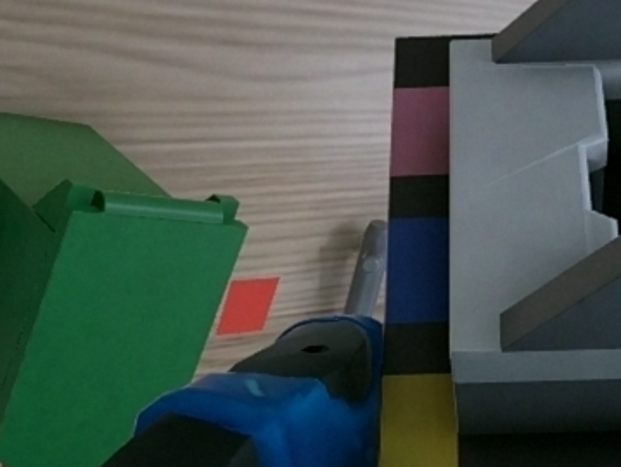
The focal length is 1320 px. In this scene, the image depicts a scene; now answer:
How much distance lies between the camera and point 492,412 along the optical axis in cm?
9.6

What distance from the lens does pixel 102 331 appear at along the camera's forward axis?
29.4 centimetres

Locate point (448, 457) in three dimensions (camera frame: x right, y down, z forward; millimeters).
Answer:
(10, 17, 98)

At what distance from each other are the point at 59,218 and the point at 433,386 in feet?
0.615

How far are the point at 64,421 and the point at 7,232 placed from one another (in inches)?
1.72

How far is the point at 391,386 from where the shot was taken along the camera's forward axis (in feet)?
0.336

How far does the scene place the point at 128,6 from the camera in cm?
35.1

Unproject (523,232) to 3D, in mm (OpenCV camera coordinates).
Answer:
(16, 0, 96)

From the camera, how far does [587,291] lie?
8.5 cm

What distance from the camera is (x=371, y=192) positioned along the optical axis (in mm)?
436

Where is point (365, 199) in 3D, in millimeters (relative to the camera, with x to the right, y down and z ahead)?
(18, -11, 436)

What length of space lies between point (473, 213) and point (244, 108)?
0.295 meters

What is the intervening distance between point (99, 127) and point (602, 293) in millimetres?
291

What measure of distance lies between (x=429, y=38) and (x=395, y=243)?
1.01 inches

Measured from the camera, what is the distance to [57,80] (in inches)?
13.76

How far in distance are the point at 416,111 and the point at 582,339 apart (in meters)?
0.039

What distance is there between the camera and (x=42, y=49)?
34.3 cm

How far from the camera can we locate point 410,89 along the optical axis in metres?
0.123
